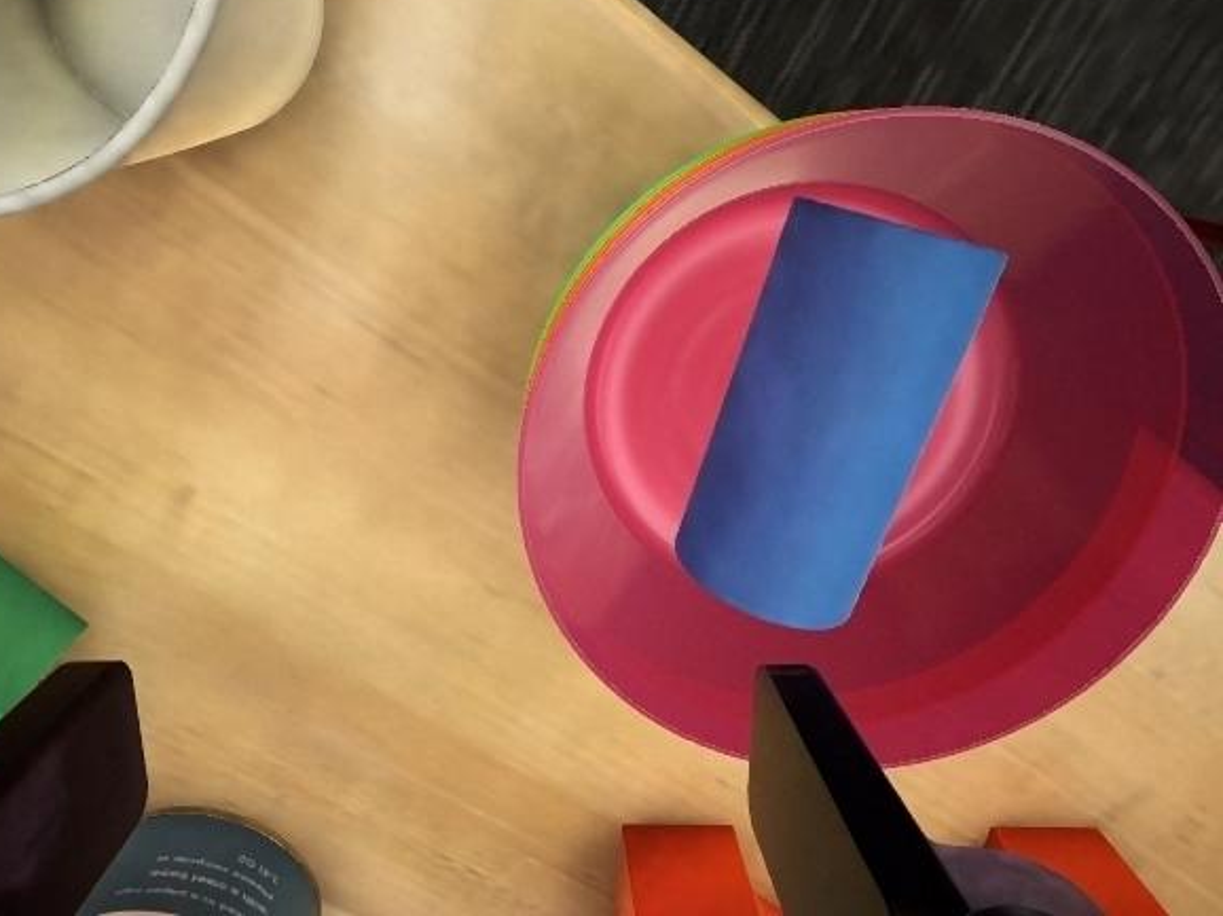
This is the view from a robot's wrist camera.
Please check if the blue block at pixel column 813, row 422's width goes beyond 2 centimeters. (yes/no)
Yes.

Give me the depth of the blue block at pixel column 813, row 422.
Around 140 millimeters.

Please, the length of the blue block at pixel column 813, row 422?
Around 75 millimeters.

